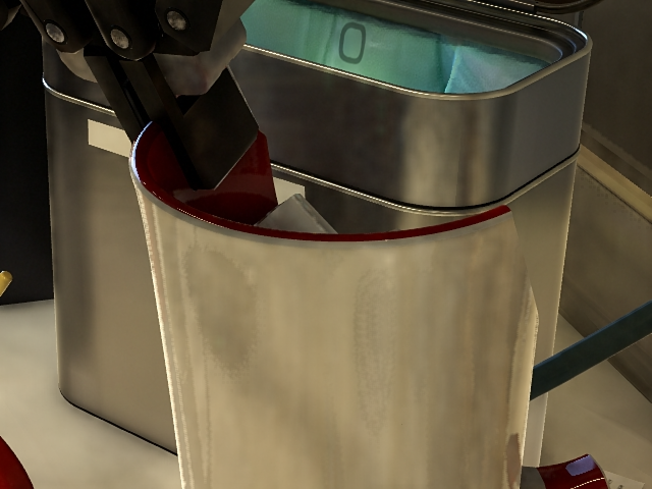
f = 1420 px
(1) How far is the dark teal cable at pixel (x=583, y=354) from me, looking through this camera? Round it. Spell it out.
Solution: Forty centimetres.
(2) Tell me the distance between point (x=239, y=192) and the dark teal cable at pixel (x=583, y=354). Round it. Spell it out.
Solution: Thirteen centimetres.
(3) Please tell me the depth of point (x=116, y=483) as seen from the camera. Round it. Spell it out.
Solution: Sixty-six centimetres.
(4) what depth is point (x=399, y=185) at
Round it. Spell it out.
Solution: Fifty-four centimetres.
